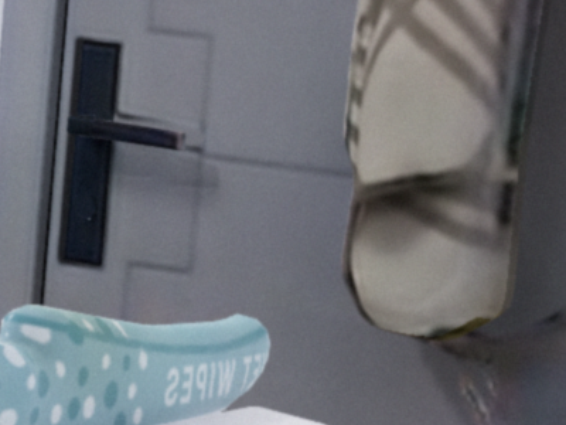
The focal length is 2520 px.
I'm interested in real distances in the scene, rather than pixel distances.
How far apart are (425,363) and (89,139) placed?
43.3 cm

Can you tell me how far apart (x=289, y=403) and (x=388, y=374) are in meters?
0.113

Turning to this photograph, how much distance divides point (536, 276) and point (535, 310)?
1.34 inches

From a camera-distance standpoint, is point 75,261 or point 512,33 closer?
point 512,33

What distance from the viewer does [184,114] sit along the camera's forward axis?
2622mm

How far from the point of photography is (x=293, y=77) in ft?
8.451

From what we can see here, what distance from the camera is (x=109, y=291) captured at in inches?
104.99

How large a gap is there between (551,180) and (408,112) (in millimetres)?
200

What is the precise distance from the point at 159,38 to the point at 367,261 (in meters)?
0.372

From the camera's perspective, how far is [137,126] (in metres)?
2.597

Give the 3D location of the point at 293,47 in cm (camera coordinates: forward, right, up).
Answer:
(257.4, 1.1, 16.8)

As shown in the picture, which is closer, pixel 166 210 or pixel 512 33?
pixel 512 33

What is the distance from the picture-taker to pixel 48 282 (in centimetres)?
269.2

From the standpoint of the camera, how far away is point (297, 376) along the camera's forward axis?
102.22 inches

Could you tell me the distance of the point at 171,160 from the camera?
103.57 inches

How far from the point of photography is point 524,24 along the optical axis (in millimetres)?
2338

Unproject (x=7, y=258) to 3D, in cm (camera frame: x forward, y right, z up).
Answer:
(270.2, -29.6, -4.9)

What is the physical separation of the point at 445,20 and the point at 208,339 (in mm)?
1194

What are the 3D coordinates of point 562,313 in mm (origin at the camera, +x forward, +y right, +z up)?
(2491, 276, -100)

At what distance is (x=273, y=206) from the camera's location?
2593mm
